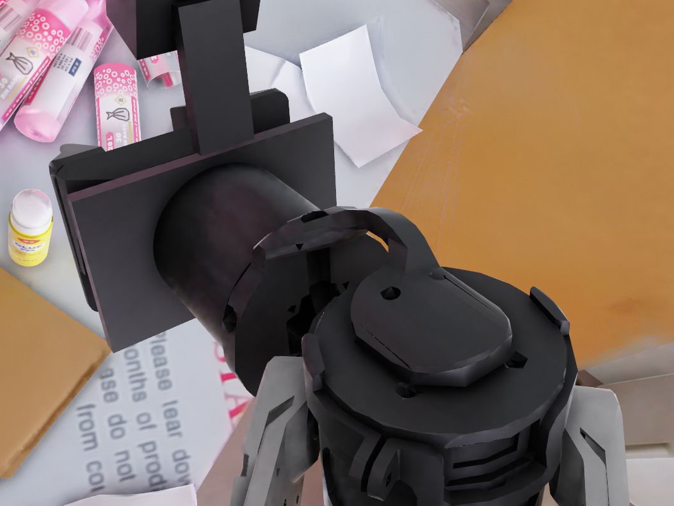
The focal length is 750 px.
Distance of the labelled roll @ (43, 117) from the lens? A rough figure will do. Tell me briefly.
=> About 20 inches.
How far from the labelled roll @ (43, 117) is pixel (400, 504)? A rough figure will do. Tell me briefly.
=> Close to 17 inches.
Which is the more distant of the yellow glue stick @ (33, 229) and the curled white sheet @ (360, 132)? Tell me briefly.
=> The curled white sheet sits farther back.
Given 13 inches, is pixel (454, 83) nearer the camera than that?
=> no
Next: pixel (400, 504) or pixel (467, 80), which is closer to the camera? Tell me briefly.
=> Pixel (400, 504), by the look of it.
